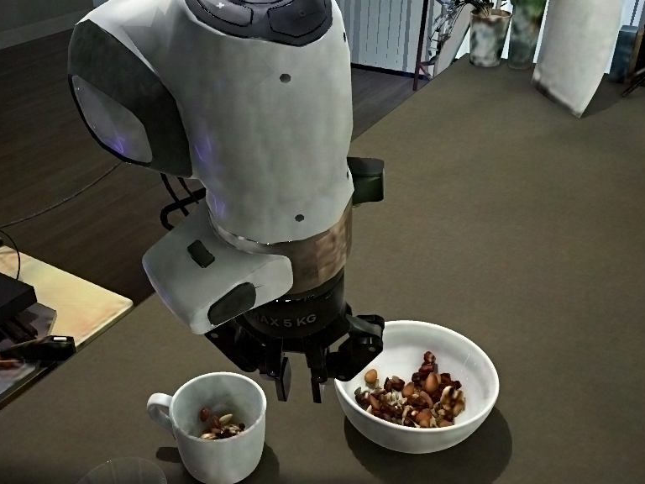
- If you stretched a string from the cylindrical container at <521, 32> straight to the pale rectangular container at <585, 29>, how long would it be? Roughly is fine.
- 0.2 meters
- For this photo, is the cylindrical container at <521, 32> or the cranberry at <385, 402> closer to the camera?
(a) the cylindrical container (b) the cranberry
- b
- camera to the pale rectangular container at <585, 29> distance pls
(a) 10.1 meters (b) 5.4 meters (c) 2.9 meters (d) 1.5 meters
- d
- Give an estimate of the distance between pixel <565, 68> and pixel <505, 370>.
(a) 1.9 meters (b) 1.0 meters
- b
- Is pixel <565, 68> further back in the scene than pixel <62, 334>?
(a) Yes (b) No
- a
- Pixel <261, 52> and pixel <505, 370>: which of them is farther from the lens?
(a) pixel <505, 370> (b) pixel <261, 52>
- a
- what's the real distance pixel <137, 294> to pixel <217, 392>
(a) 1.8 meters (b) 1.3 meters
- a
